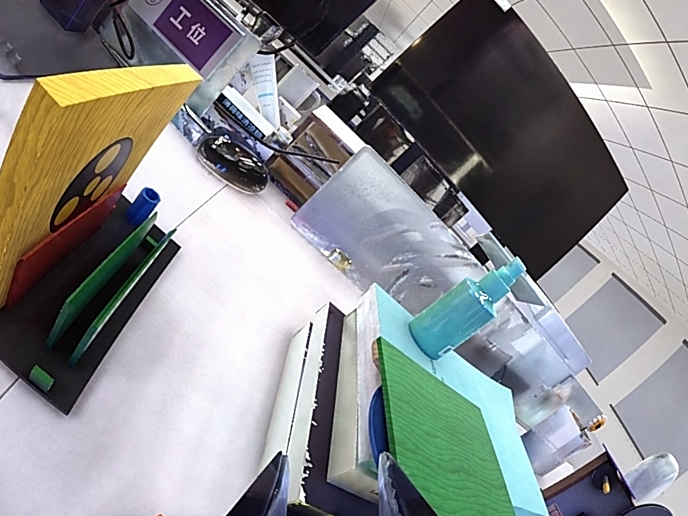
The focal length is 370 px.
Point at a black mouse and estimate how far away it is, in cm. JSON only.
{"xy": [216, 149], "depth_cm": 45.6}
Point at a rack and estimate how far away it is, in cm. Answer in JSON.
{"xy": [101, 265], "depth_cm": 16.7}
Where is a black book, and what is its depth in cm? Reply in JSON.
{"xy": [321, 374], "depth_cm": 25.6}
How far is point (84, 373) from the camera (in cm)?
15.7
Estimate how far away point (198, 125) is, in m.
0.469
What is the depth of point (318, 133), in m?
0.684
